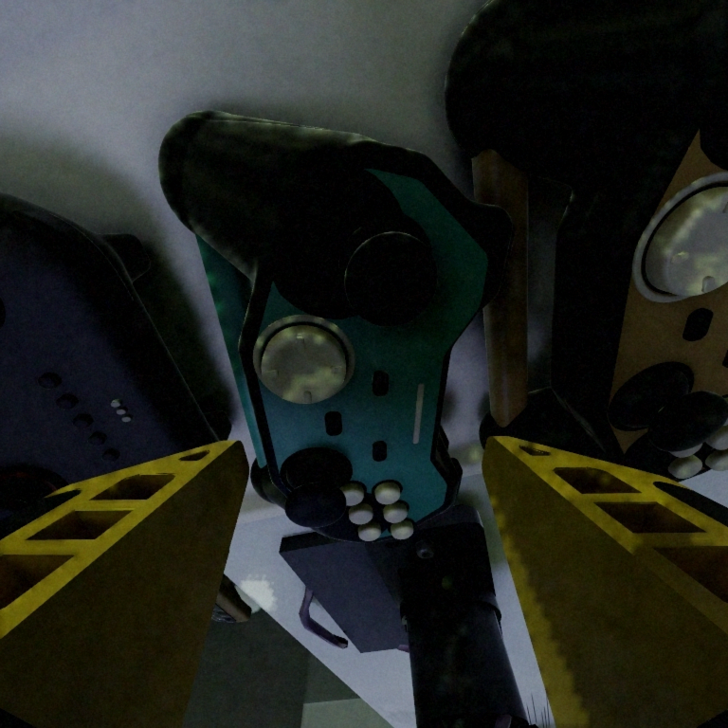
- For the log: distance between the teal black game controller located at (348, 288) and point (120, 156)? A rough figure will do. Use a full sentence.
- The segment joining the teal black game controller located at (348, 288) and point (120, 156) has a length of 10cm.
- Determine whether point (93, 202) or the teal black game controller located at (348, 288) is closer to the camera. Use a full sentence.
- In this photo, of point (93, 202) and the teal black game controller located at (348, 288), the one closer to the camera is the teal black game controller located at (348, 288).
- Need to know if point (530, 122) is further from the camera than point (120, 156).
- No
- What's the distance from my viewpoint to point (115, 126)? A rough figure will do. Tell me briefly.
- The camera is separated from point (115, 126) by 9cm.
- For this image, determine the depth of point (598, 418). A rough figure will do. Tell me briefly.
- Point (598, 418) is at a depth of 9cm.
- Compute the depth of point (292, 392) in camera coordinates. A rough figure will do. Tell me briefly.
- The z-distance from the camera to point (292, 392) is 8cm.
- camera to point (634, 378) distance pls
A rough figure will do. Tell me briefly.
- Measured from the camera, point (634, 378) is 8cm away.
